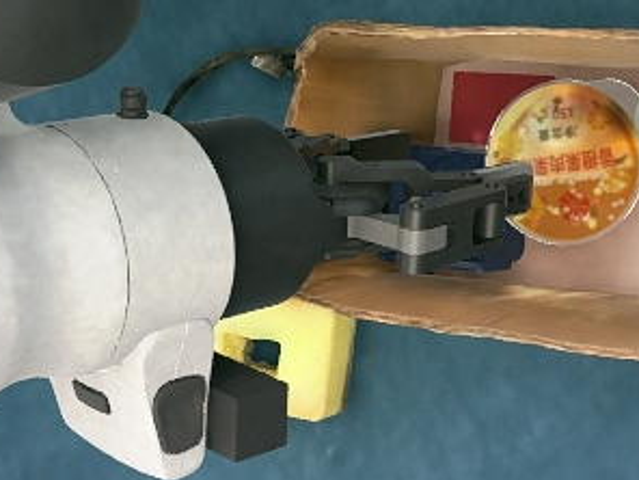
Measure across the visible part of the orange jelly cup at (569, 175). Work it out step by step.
Actual span: about 8.3 cm
Edges: (569, 80), (569, 244)
Span in pixels = 244 - 80 = 164 px
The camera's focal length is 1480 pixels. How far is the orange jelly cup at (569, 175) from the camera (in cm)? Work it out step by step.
Distance from the camera = focal length * actual span / span in pixels = 1480 * 8.3 / 164 = 74.9 cm
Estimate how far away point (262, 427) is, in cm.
54.5
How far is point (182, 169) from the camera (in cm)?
50.4
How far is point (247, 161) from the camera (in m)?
0.532
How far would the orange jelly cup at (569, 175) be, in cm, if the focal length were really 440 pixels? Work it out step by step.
Distance from the camera = focal length * actual span / span in pixels = 440 * 8.3 / 164 = 22.3 cm
